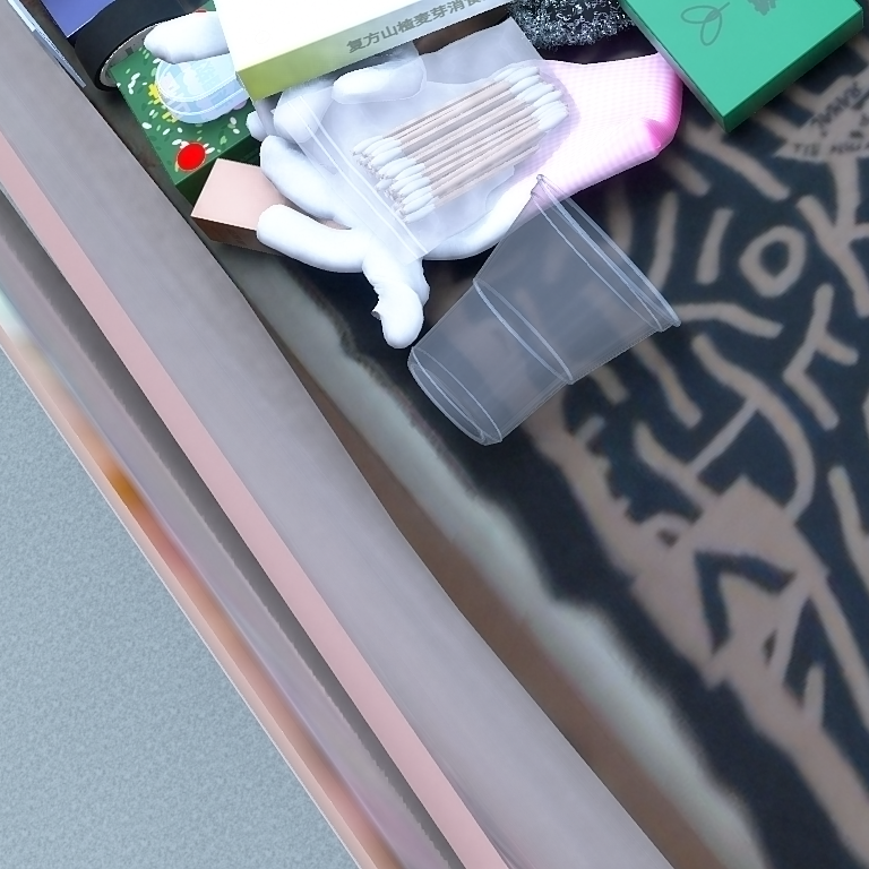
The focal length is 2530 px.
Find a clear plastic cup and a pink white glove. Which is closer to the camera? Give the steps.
Clear plastic cup: pixel (524, 316), depth ≈ 78.4 cm
Pink white glove: pixel (204, 39), depth ≈ 87.2 cm
Depths: 78.4 < 87.2
Closer to the camera: clear plastic cup
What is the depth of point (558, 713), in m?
0.779
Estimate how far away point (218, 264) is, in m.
0.896
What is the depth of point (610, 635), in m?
0.784
